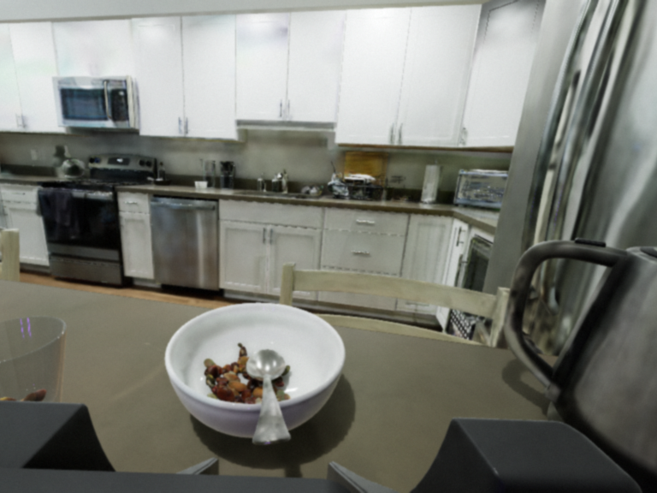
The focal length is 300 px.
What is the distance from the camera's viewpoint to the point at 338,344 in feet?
0.97

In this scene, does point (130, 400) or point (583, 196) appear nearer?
point (130, 400)

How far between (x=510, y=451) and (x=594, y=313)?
321mm

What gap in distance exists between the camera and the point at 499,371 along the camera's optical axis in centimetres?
40.5

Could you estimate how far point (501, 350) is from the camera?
456 millimetres

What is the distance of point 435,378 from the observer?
376 mm

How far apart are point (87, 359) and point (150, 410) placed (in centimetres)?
12.9

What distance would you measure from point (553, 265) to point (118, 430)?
0.94 meters

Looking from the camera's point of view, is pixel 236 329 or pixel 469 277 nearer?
pixel 236 329

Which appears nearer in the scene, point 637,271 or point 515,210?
point 637,271

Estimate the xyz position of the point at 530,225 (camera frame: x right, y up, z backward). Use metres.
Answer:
(0.541, 0.057, -0.918)

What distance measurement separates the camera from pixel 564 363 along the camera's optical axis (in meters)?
0.31

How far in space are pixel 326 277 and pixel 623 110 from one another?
2.358 ft

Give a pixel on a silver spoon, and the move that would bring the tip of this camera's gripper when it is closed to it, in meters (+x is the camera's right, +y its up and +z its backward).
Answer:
[272, 363], offset (-0.036, -0.023, -0.181)

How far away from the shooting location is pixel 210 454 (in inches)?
9.44

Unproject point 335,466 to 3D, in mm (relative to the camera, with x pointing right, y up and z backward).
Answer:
(1, -89, -124)

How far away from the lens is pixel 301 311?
34.9 centimetres

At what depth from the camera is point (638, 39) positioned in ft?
2.34
